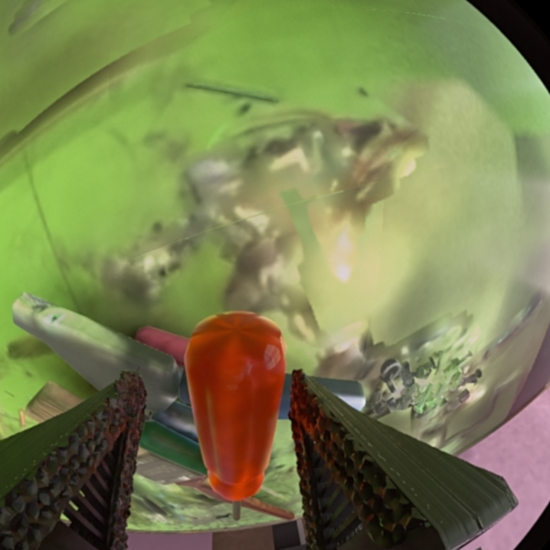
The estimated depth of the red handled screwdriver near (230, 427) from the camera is 7.6 cm.
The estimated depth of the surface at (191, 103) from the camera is 10.5 cm.
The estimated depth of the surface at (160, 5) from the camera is 8.5 cm.
